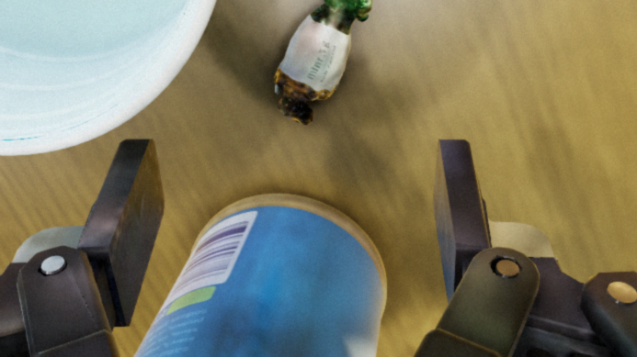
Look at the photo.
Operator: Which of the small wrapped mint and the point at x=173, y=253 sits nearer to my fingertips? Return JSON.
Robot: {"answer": "small wrapped mint"}
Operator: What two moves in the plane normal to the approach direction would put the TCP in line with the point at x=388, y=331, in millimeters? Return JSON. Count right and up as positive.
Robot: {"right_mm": 26, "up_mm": -123}
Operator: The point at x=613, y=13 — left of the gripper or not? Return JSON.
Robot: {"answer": false}
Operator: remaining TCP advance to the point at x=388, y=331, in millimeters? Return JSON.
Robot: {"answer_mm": 52}
